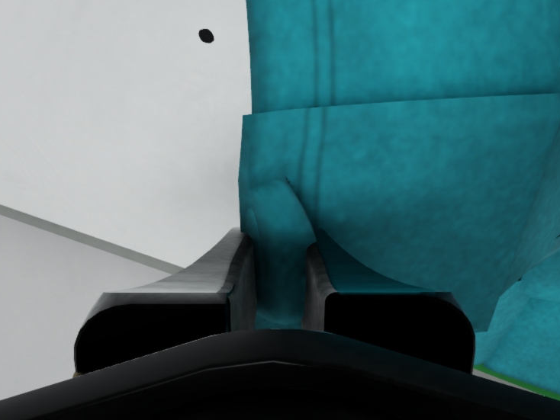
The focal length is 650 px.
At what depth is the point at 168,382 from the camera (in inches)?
3.09

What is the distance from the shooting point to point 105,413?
0.263 ft

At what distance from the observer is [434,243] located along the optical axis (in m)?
0.17

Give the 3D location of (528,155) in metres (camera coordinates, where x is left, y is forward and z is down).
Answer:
(-0.060, 0.157, -0.013)

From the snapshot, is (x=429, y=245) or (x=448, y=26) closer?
(x=448, y=26)

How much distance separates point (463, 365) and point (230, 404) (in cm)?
4.6

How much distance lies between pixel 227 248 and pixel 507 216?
7.6 cm

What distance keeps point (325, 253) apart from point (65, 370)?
1.098 feet

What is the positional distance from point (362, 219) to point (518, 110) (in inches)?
1.81

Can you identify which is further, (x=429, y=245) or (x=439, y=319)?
(x=429, y=245)

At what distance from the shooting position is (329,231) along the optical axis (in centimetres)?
16.9

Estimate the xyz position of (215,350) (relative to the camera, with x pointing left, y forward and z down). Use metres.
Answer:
(0.008, 0.081, 0.017)

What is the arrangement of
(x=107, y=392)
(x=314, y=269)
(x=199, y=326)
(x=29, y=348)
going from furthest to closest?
(x=29, y=348) > (x=314, y=269) > (x=199, y=326) > (x=107, y=392)

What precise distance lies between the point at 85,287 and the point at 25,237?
0.236 feet

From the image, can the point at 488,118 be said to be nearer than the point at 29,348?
Yes

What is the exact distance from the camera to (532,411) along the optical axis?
83 millimetres

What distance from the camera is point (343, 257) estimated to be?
142mm

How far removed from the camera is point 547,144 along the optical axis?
0.16 metres

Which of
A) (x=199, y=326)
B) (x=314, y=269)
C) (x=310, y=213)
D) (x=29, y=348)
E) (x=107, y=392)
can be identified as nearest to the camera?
(x=107, y=392)

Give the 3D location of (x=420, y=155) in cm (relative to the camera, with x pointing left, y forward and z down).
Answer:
(-3.3, 15.5, -1.3)

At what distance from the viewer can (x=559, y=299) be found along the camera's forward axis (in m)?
0.31

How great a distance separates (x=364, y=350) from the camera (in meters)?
0.08

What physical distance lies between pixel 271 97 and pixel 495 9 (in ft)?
0.18
